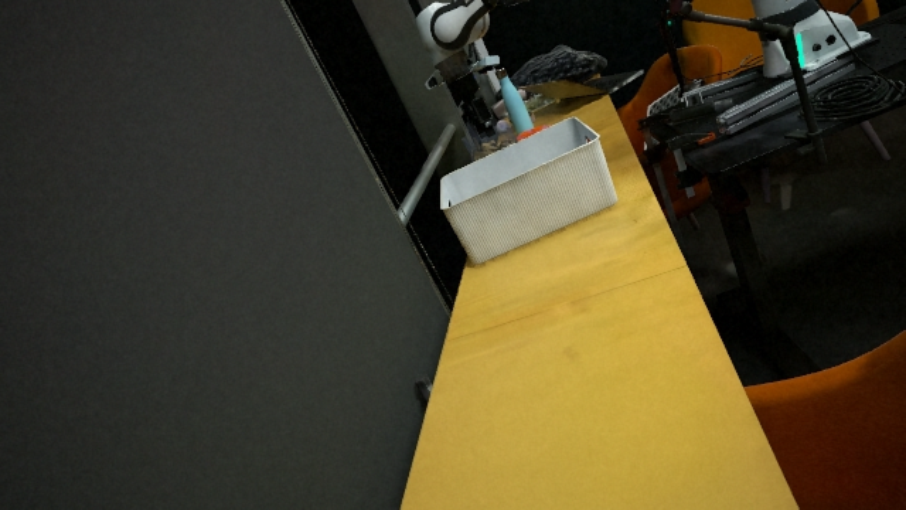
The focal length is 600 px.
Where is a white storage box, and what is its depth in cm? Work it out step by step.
Location: (514, 187)
Edge pixels: (450, 223), (604, 155)
Size in the image = sqrt((604 - 450)^2 + (223 - 155)^2) = 168 px
Actual size ≈ 36.5 cm
Depth = focal length * actual size / size in the image = 600 * 36.5 / 168 = 130.4 cm
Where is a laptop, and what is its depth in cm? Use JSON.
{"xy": [582, 89], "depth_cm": 228.1}
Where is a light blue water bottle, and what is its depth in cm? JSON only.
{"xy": [513, 99], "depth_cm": 220.1}
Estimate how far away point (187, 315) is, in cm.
62.7
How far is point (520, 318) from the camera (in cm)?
109.9
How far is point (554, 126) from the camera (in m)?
1.55
